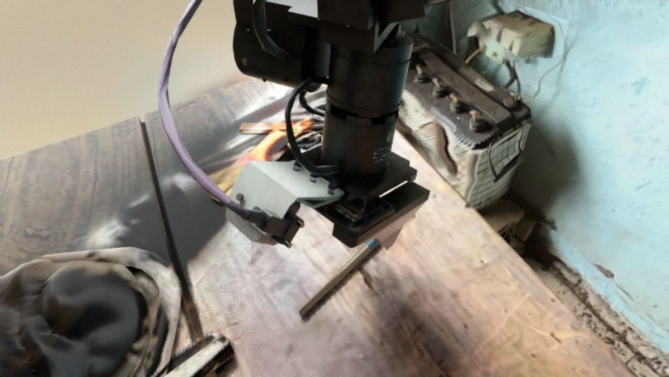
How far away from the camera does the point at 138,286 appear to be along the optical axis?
1.501 ft

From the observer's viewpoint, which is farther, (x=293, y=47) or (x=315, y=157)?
(x=315, y=157)

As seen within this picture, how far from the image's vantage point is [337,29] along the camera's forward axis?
0.788ft

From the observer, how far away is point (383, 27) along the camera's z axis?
9.81 inches

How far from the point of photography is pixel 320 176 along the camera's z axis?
1.064 ft

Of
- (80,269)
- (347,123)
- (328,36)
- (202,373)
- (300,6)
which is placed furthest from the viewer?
(80,269)

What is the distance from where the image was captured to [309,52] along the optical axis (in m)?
0.29

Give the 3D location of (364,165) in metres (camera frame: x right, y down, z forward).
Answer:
(0.023, -0.017, 0.313)

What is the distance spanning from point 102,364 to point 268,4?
35.9 cm

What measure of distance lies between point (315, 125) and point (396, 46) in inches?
14.76

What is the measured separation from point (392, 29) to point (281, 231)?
156 millimetres

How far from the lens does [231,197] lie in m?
0.30

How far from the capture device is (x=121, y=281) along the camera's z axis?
0.45 meters

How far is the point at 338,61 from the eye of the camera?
27.8 cm

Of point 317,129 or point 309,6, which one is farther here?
point 317,129

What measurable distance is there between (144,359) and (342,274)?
211 mm

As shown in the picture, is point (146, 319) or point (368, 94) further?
point (146, 319)

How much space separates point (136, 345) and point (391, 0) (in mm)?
391

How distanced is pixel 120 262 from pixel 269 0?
1.185 ft

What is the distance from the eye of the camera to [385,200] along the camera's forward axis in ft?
1.09

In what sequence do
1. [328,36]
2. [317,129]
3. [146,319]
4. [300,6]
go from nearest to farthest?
[328,36] → [300,6] → [146,319] → [317,129]

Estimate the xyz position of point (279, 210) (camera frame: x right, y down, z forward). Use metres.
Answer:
(-0.038, 0.015, 0.278)

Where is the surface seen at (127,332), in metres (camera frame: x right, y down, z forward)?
(-0.209, 0.146, 0.412)
